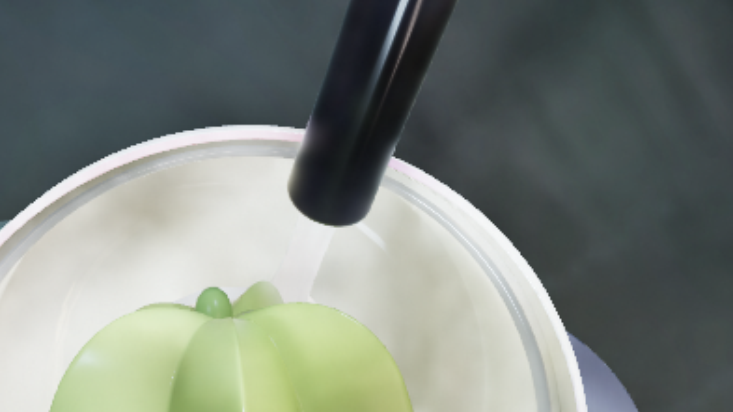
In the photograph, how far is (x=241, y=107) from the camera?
0.647 ft

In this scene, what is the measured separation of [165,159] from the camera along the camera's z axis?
146mm

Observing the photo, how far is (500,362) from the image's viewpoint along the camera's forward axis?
18.5 cm

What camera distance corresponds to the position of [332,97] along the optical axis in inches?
4.84

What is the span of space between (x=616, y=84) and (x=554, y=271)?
0.05 metres

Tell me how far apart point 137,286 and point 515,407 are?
8.3 cm

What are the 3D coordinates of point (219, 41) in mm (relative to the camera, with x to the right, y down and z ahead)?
(-33, -36, 194)

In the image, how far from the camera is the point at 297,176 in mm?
134

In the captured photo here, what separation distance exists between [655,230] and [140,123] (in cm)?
12.3

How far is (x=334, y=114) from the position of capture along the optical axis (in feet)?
0.41

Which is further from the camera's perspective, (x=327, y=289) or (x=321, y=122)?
(x=327, y=289)

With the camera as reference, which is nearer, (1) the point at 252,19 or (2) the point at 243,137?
(2) the point at 243,137

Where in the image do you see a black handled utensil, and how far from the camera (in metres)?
(345, 164), 0.128 metres

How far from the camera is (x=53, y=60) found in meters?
0.19

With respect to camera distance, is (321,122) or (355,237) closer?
(321,122)

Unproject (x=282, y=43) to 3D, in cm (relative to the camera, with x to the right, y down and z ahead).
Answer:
(-1.9, -3.6, 19.7)

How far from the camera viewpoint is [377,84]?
0.12 meters

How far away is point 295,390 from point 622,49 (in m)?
0.14
